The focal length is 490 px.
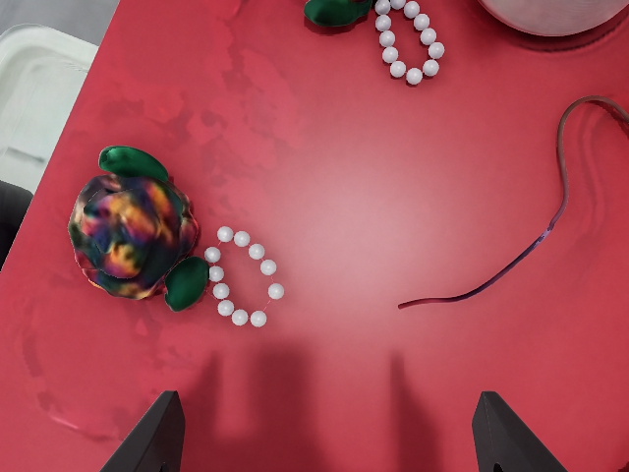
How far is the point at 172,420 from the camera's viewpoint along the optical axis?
0.362 feet

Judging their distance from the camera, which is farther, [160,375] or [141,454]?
[160,375]

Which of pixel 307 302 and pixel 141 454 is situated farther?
pixel 307 302

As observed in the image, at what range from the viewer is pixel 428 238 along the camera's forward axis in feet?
0.699

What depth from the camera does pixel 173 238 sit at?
0.644 ft

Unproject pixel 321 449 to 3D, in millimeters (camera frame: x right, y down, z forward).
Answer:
(3, 91, 208)

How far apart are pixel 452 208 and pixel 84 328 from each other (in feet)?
0.554

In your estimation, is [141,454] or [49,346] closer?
[141,454]

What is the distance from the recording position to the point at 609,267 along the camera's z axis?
212mm

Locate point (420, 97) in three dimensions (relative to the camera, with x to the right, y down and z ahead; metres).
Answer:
(0.047, -0.061, 0.217)

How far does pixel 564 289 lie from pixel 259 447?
14.8 cm

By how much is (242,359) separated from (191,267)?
4.6cm

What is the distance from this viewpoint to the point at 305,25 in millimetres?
220

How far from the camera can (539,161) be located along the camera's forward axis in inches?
8.45

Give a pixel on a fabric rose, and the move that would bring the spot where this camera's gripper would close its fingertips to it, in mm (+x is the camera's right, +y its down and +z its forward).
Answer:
(120,256), offset (-77, -33, 67)

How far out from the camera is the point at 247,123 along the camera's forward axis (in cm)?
21.7

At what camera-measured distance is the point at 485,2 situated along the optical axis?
21.1 cm

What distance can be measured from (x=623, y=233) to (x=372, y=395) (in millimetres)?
130
